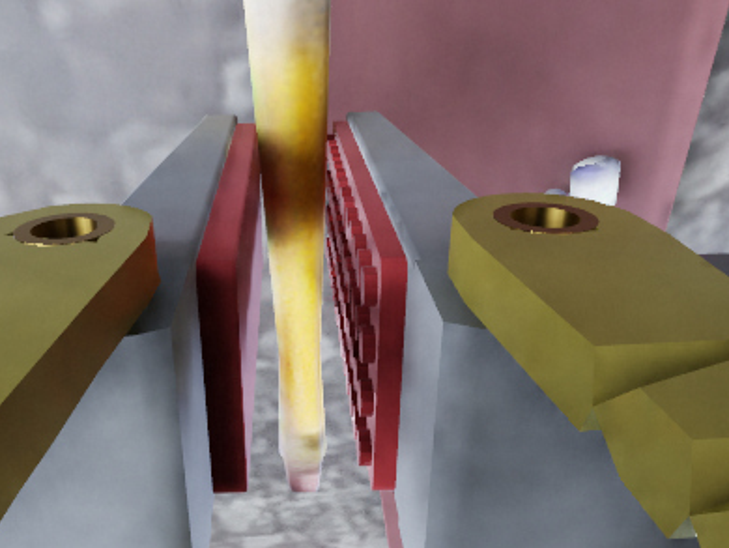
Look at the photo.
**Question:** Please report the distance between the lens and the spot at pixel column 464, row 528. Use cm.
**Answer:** 4.7 centimetres.

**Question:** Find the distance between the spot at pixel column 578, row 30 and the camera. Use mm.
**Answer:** 128 millimetres.

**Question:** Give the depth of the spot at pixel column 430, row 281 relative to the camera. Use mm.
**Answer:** 47 millimetres.

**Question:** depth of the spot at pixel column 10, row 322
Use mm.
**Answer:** 30 millimetres.

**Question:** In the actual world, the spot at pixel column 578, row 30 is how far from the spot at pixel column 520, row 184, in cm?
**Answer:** 3.1 centimetres.

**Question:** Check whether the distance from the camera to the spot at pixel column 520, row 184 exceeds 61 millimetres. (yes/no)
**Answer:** Yes.

